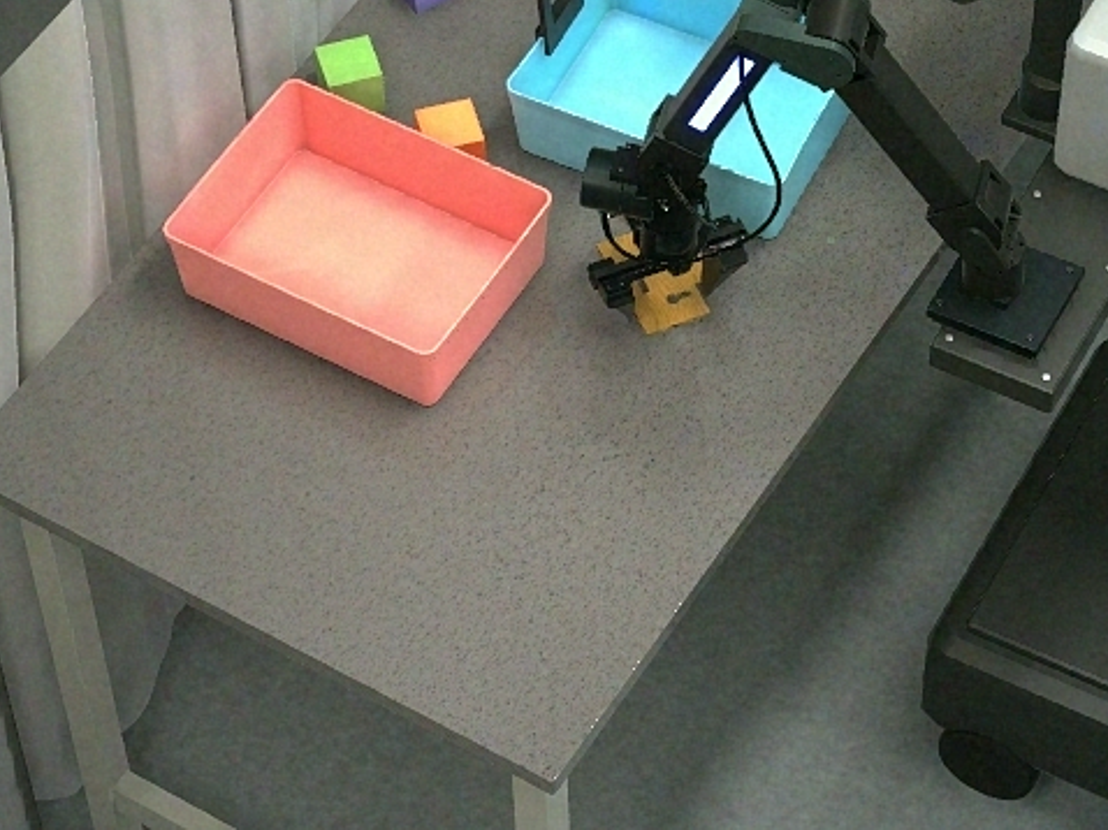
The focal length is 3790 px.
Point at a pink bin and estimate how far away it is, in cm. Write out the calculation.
Pixel: (427, 272)
Edges: (211, 169), (509, 309)
Apparent span = sqrt((509 - 211)**2 + (309 - 169)**2) = 329 px
True span ~ 34.7 cm
Depth = focal length * true span / apparent span = 3790 * 34.7 / 329 = 399.7 cm
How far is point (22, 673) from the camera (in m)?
4.255
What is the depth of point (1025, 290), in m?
3.771
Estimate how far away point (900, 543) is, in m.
4.691
